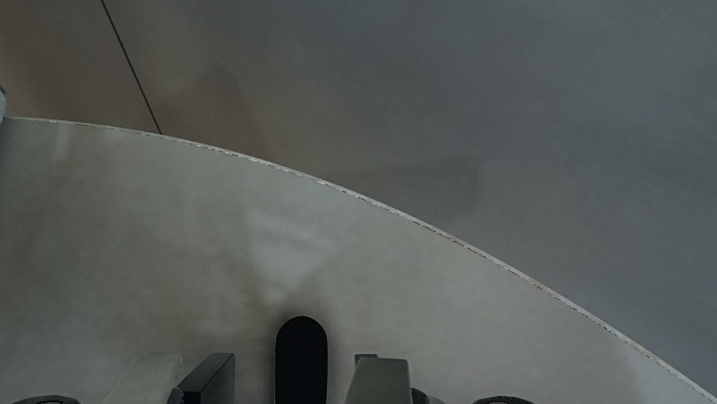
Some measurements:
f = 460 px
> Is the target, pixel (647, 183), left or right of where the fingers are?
Right for pixel (647, 183).
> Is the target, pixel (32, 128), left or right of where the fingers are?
Left for pixel (32, 128).
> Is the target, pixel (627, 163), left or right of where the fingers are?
Right for pixel (627, 163).
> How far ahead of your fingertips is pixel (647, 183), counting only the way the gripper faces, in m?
0.232 metres more.
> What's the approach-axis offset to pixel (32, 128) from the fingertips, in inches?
3.3 inches in the pointing direction.
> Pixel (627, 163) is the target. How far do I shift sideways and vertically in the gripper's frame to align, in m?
You'd move 0.250 metres right and 0.102 metres up.
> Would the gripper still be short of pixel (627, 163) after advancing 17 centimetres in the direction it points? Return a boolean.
True
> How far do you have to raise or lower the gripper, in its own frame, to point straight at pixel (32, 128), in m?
You'd move 0.098 metres up.
